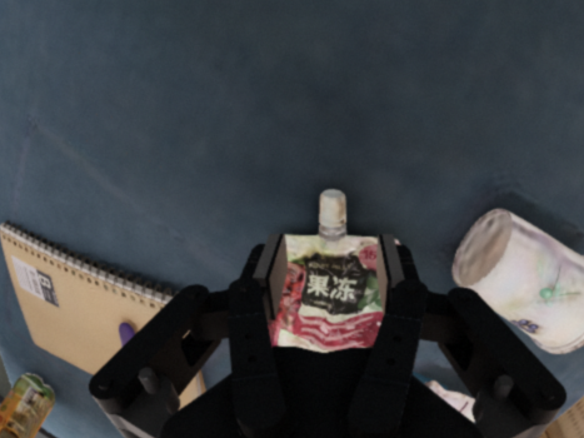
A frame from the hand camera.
How far must the arm move sideways so the gripper is aligned with the white paper cup located at <507, 252>?
Options: 92mm to the left | 92mm to the right
92mm to the right
Along the gripper's forward direction, how far do the fingertips have left to the brown spiral notebook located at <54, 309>?
Options: 63mm | 100mm | 40mm | 25mm
40mm
Would you say the brown spiral notebook is left or right of the gripper?
Options: right | left
left
Estimate the sideways and vertical offset of the spot at <29, 320> from the gripper's line of sight.
Options: 324mm to the right and 142mm up | 324mm to the left and 142mm down | 324mm to the right and 142mm down | 324mm to the left and 142mm up
324mm to the left and 142mm down
With depth held fixed, what translation aligns the gripper with the spot at <415, 89>?
Options: 46mm to the left and 69mm up | 46mm to the left and 69mm down | 46mm to the right and 69mm down | 46mm to the right and 69mm up
46mm to the right and 69mm up
How far in front of the end effector tip, along its axis, is the white paper cup located at <507, 252>? (in millimeters)
8mm.
